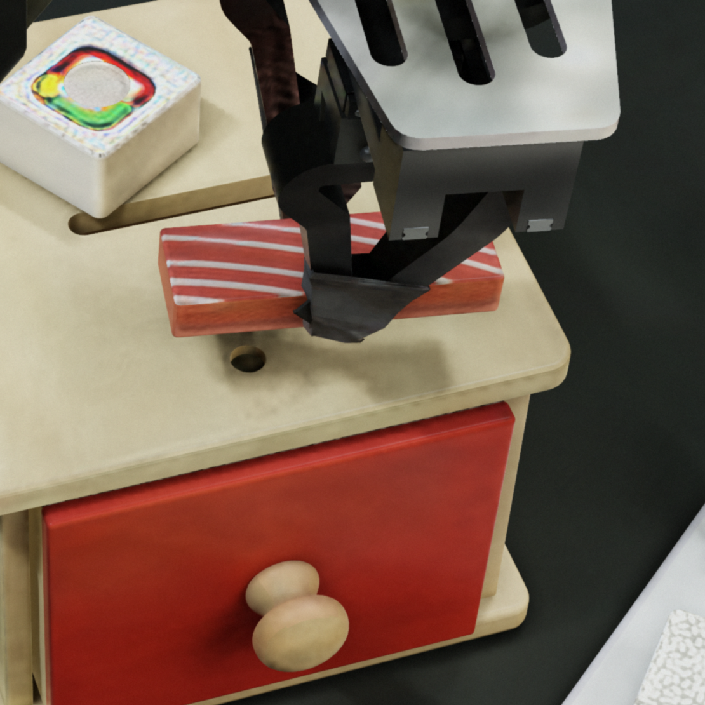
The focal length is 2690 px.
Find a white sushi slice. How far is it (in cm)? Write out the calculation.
Location: (93, 120)
Endpoints: (17, 70), (173, 161)
Size in the image = √((173 − 17)² + (161 − 70)²) = 181 px
Real size ≈ 4.5 cm
Depth = focal length × real size / size in the image = 2690 × 4.5 / 181 = 66.9 cm
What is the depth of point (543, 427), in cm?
76.4
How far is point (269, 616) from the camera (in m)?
0.638
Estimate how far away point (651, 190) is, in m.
0.829
